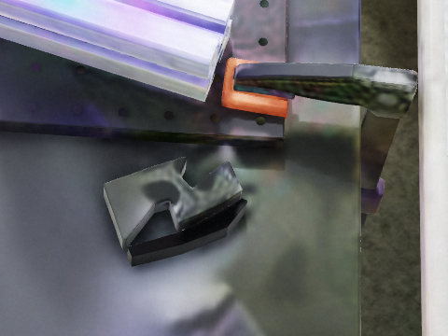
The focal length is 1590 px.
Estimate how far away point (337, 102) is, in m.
0.866
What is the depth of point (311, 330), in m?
0.826
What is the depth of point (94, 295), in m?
0.833
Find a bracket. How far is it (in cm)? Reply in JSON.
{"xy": [162, 189], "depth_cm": 84.4}
